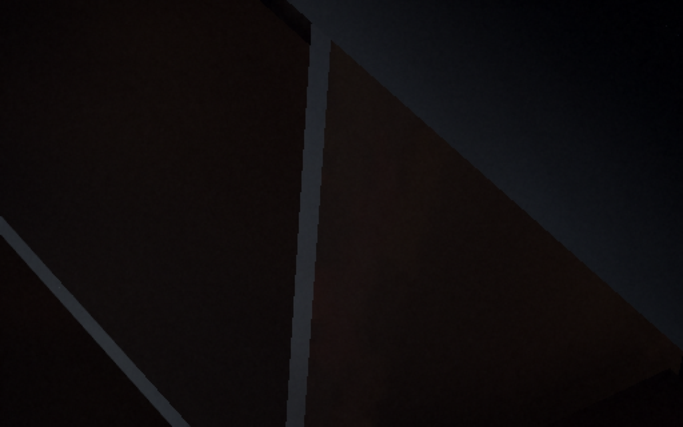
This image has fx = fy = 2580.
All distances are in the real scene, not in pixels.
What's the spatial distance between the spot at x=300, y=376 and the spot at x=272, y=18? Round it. approximately 57 cm
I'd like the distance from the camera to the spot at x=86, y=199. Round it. approximately 184 cm
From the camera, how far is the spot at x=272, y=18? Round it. approximately 203 cm
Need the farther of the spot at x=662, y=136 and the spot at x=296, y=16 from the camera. the spot at x=296, y=16
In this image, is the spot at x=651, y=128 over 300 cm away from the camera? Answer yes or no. no
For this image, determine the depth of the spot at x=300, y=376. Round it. approximately 151 cm
